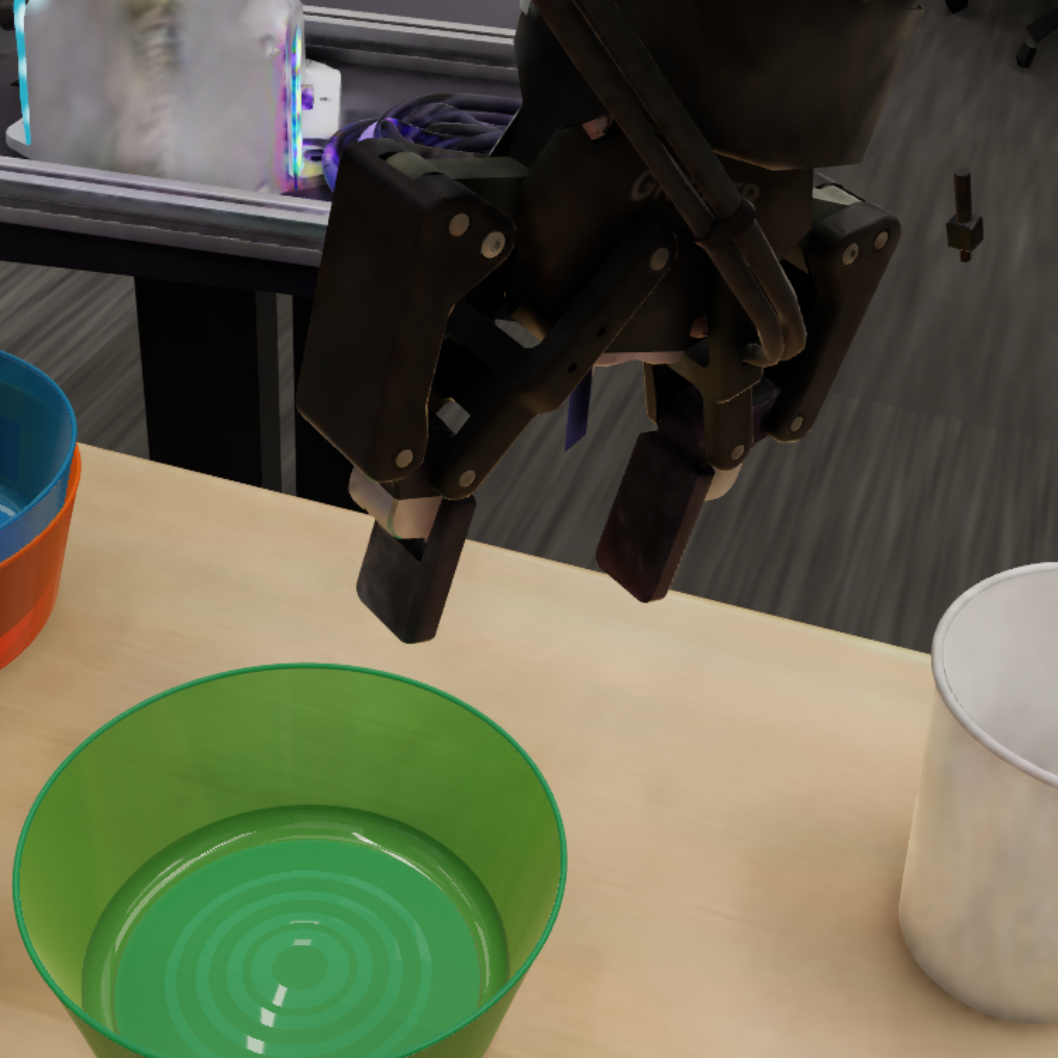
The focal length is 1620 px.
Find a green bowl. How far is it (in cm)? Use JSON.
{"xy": [297, 869], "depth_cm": 40.7}
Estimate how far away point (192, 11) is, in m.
0.812
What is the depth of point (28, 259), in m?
0.856
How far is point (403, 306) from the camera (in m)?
0.287
